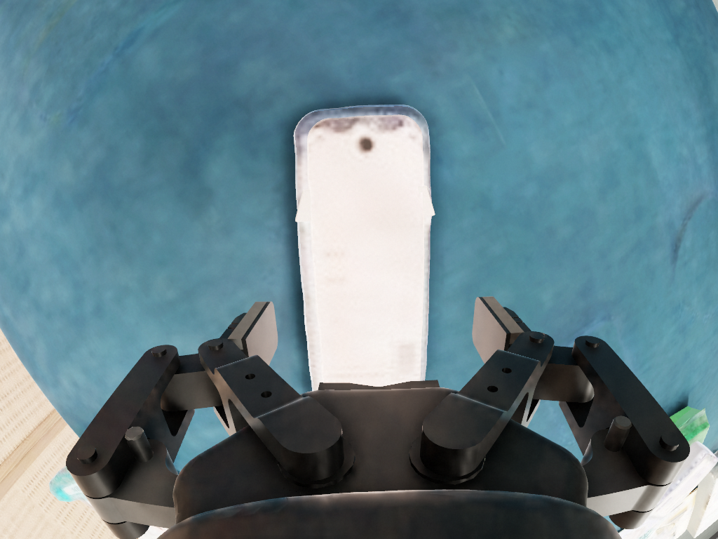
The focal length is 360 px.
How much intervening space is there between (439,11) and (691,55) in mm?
208

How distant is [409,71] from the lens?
0.548 feet

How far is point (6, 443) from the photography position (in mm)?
506

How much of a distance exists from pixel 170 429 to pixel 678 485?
15.98 inches

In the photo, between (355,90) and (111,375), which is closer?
(355,90)

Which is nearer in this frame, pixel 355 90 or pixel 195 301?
pixel 355 90

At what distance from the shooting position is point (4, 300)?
0.21 m

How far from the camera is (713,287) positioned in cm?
20.3

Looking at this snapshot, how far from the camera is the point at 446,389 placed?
0.08 metres

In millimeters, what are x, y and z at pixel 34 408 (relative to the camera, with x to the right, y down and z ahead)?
(-894, 384, 642)

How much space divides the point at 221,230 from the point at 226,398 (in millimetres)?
129

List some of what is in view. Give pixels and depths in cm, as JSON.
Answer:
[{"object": "phone case package", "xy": [382, 250], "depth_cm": 17.8}]

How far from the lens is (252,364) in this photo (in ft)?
0.28

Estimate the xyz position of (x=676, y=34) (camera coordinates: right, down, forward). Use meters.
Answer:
(0.235, -0.173, 0.146)

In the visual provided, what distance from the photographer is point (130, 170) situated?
0.592 ft

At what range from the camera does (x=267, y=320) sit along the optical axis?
0.14 m

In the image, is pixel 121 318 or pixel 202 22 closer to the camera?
pixel 202 22

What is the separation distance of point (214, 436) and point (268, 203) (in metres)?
0.18
